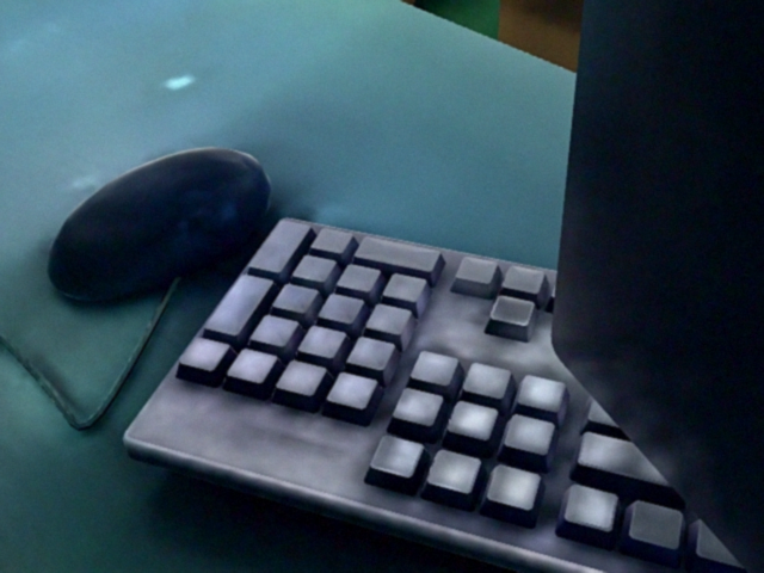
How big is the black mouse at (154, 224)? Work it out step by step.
Real span ~ 10.6 cm
Edges: (49, 278), (263, 170)
Apparent span = sqrt((263 - 49)**2 + (278 - 170)**2) = 240 px
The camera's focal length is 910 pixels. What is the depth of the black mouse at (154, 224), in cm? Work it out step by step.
Depth = focal length * real span / apparent span = 910 * 10.6 / 240 = 40.2 cm
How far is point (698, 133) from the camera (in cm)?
17.0
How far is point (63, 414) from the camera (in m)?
0.35
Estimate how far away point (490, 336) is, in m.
0.34
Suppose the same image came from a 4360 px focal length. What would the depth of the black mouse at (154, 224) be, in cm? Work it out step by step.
Depth = focal length * real span / apparent span = 4360 * 10.6 / 240 = 192.6 cm
